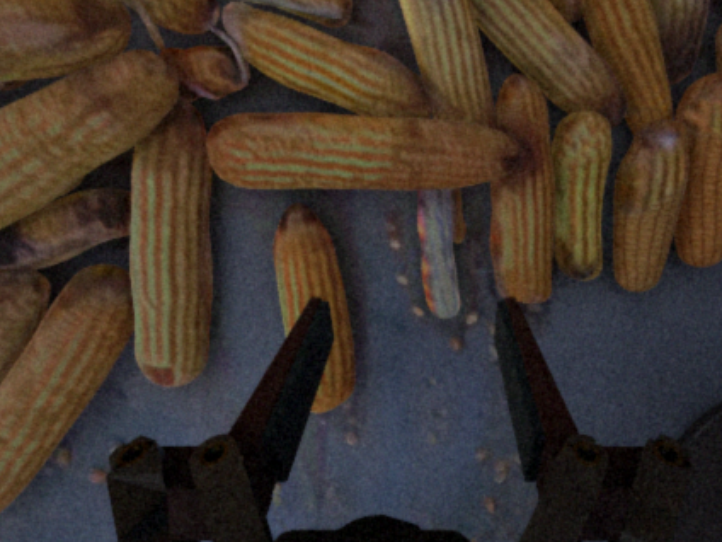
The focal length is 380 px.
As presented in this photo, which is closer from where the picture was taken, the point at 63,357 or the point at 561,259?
the point at 561,259

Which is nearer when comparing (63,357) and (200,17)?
(200,17)

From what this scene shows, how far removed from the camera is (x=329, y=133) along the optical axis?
25.2 cm

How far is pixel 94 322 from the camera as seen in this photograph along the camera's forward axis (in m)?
0.29

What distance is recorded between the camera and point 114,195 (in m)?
0.29

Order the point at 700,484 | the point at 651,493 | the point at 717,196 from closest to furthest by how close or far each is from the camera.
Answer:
the point at 651,493
the point at 717,196
the point at 700,484

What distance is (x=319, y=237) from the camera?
28.3 centimetres

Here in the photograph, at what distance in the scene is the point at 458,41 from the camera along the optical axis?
245 millimetres

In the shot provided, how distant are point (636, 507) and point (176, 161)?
29.9 centimetres

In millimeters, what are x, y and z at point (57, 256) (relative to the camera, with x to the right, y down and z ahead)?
(-200, -13, 307)

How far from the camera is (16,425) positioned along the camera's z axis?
30.1 centimetres

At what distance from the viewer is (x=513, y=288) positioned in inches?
10.43

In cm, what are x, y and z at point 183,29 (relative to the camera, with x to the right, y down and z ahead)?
(-11.6, -16.7, 27.9)

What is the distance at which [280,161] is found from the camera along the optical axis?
0.27 m

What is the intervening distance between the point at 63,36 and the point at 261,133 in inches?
4.12

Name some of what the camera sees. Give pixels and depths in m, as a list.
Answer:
- thick yellow-orange ear [5,469]: 0.312 m
- orange ear [627,46]: 0.239 m

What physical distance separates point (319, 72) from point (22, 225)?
216mm
